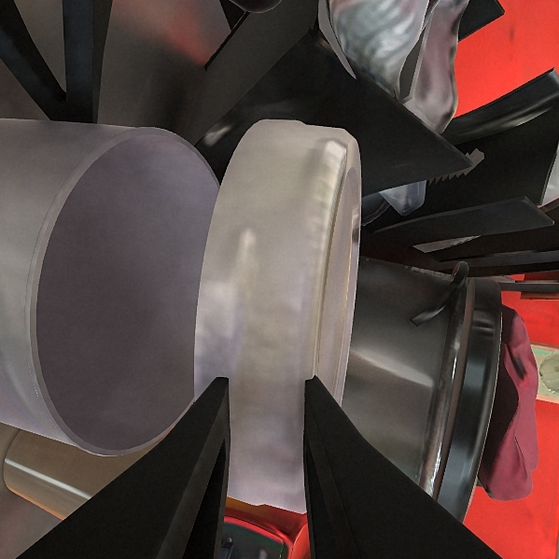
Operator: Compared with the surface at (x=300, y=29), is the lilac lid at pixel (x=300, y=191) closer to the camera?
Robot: yes
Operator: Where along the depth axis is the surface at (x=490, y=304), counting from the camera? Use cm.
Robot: about 31.2 centimetres
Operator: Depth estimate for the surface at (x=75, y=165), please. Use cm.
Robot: about 12.9 centimetres
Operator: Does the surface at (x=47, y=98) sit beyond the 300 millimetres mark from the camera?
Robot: no
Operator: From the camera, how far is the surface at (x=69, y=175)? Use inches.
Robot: about 5.0 inches
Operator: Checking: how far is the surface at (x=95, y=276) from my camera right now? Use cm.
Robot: about 25.0 centimetres
